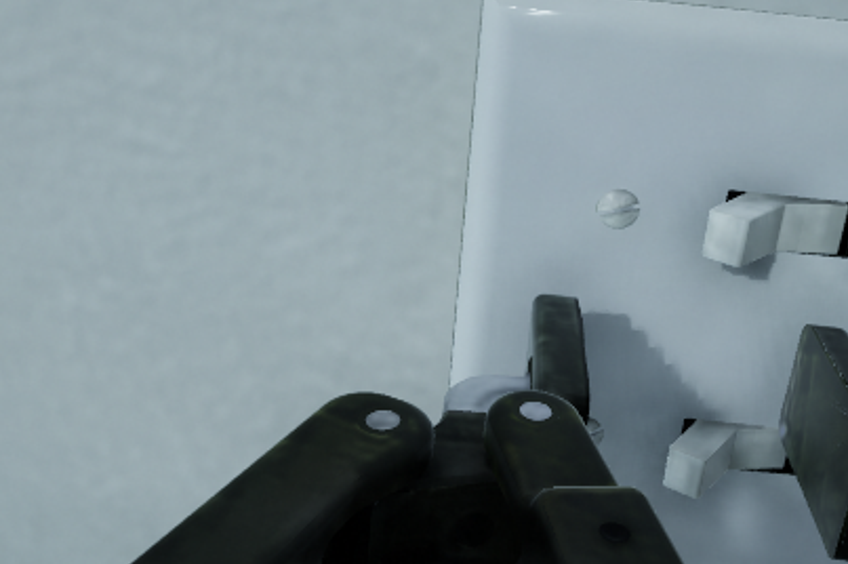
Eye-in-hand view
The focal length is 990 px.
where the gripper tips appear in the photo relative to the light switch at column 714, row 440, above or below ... above
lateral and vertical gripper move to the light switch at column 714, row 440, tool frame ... right by 0.3 in, down by 0.8 in
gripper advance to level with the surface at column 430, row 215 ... 0.7 in
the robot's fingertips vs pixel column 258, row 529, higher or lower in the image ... higher
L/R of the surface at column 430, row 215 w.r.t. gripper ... left
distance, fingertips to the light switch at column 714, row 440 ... 0.9 in
